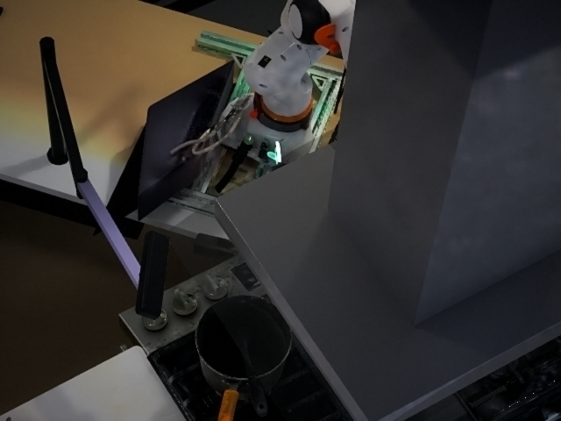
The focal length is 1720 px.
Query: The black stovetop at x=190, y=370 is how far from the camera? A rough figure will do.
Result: Approx. 3.5 m.
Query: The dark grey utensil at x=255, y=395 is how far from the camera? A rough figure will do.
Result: Approx. 3.3 m.
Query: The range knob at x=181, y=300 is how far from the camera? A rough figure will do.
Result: Approx. 3.6 m.
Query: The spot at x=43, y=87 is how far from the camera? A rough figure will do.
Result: Approx. 4.1 m.
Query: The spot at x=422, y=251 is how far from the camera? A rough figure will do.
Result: Approx. 2.6 m.
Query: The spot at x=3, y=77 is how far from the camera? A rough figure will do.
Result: Approx. 4.1 m.
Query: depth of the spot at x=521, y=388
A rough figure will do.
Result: Approx. 3.6 m.
